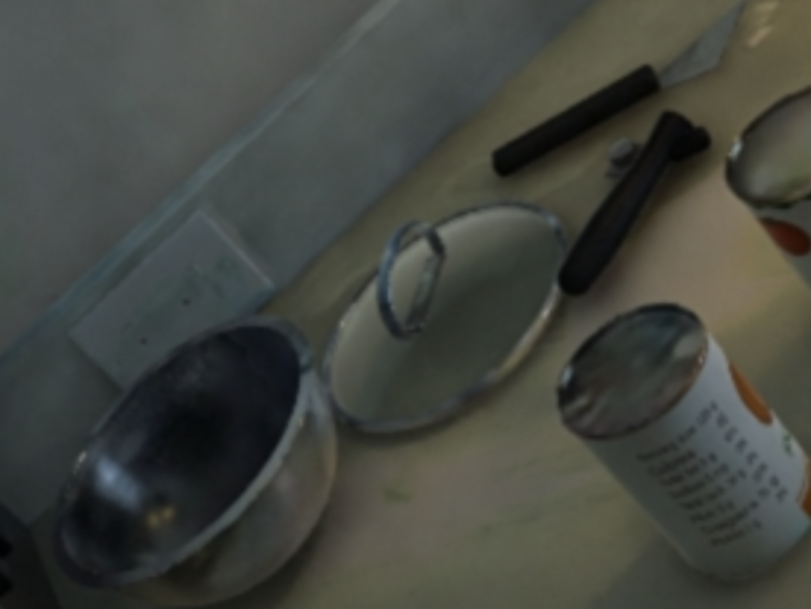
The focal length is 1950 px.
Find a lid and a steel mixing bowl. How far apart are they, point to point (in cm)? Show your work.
Lid: pixel (398, 375), depth ≈ 114.4 cm
Steel mixing bowl: pixel (160, 469), depth ≈ 122.3 cm
Difference in the image plane ≈ 15.7 cm
Depth difference = 122.3 - 114.4 = 7.9 cm
Total distance = sqrt(difference in the image plane^2 + depth difference^2) = sqrt(15.7^2 + 7.9^2) = 17.6 cm
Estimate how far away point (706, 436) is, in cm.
84.4
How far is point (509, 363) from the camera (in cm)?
110.0
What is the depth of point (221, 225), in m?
1.310
